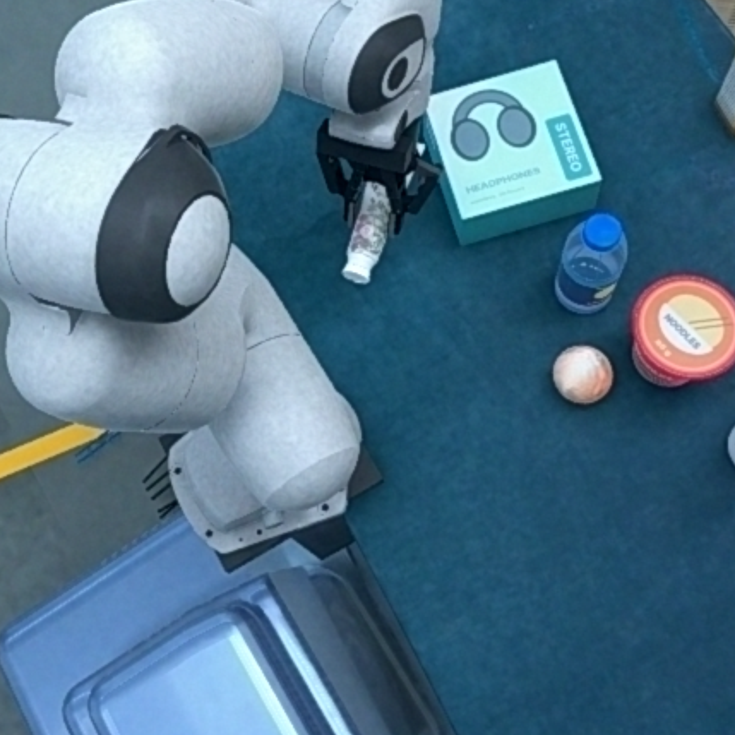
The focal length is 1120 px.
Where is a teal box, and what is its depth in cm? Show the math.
Pixel: (514, 172)
Opposite edges: (490, 79), (532, 226)
Size in pixels = sqrt((532 - 490)^2 + (226 - 79)^2) = 153 px
Actual size ≈ 18.2 cm
Depth = focal length * actual size / size in pixels = 1120 * 18.2 / 153 = 133.2 cm
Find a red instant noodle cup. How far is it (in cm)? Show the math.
Pixel: (687, 348)
Opposite edges: (688, 276), (688, 379)
Size in pixels = 379 - 276 = 103 px
Actual size ≈ 11.0 cm
Depth = focal length * actual size / size in pixels = 1120 * 11.0 / 103 = 119.6 cm
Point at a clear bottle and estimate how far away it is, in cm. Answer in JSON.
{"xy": [586, 290], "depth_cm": 122.6}
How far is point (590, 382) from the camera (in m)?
1.218
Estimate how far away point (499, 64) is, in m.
1.443
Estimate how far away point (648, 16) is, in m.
1.433
